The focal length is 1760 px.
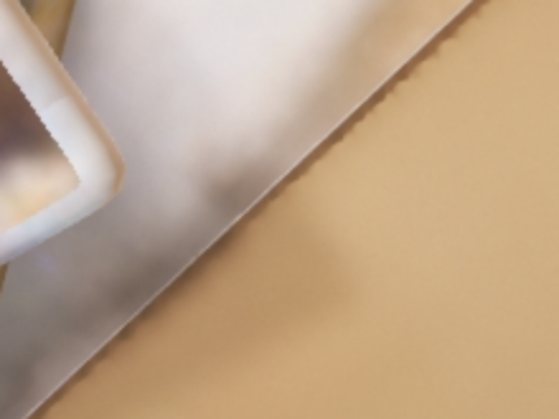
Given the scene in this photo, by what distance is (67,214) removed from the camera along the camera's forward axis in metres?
0.241

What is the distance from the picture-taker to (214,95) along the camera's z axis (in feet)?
0.862

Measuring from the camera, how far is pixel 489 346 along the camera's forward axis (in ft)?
0.861

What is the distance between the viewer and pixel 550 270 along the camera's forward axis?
25.7cm

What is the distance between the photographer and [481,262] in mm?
260

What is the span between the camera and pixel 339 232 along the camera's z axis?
26.5 cm

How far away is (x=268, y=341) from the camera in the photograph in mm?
272

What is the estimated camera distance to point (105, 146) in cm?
24.1
